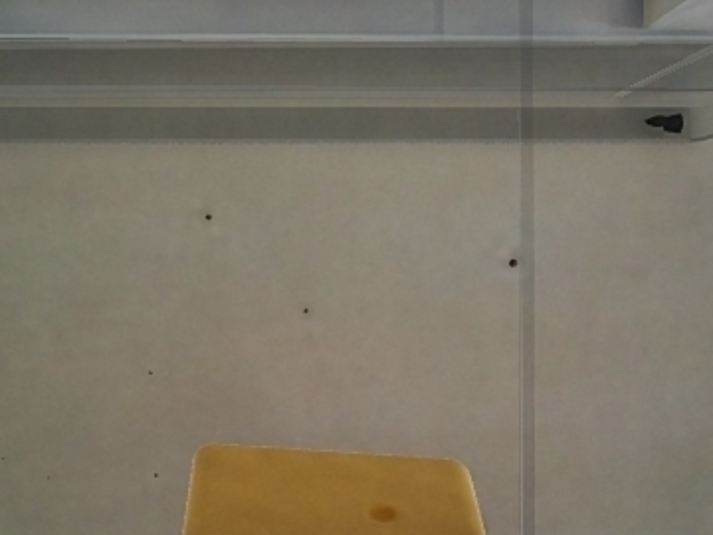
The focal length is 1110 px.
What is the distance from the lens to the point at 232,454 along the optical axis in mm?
137

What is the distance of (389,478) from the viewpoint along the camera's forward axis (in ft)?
0.44

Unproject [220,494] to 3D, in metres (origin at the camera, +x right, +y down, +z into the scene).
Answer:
(-0.016, 0.026, 0.129)

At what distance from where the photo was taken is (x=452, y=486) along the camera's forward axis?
0.443 feet

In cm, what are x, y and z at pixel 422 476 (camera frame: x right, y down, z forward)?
(0.8, 2.6, 13.7)

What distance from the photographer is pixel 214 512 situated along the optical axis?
126 mm

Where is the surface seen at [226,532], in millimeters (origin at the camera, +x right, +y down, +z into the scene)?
(-14, 29, 122)

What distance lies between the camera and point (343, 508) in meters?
0.13

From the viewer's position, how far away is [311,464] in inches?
5.38

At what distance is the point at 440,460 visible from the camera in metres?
0.14

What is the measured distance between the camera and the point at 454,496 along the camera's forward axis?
0.436ft

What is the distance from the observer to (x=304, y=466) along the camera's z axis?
0.14 m
